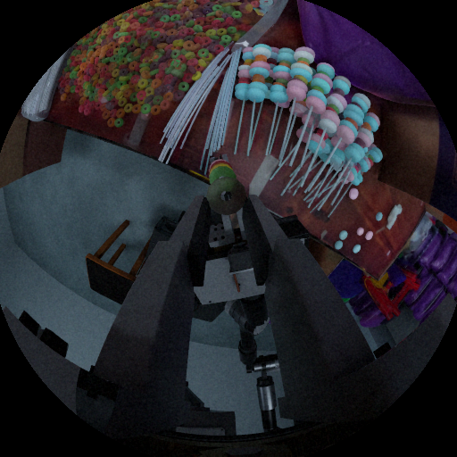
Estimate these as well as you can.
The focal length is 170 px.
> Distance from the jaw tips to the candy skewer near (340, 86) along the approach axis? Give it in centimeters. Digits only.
11.9
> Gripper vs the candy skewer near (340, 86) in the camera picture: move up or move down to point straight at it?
up
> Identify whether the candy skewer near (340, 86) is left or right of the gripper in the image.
right
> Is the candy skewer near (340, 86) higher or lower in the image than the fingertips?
higher
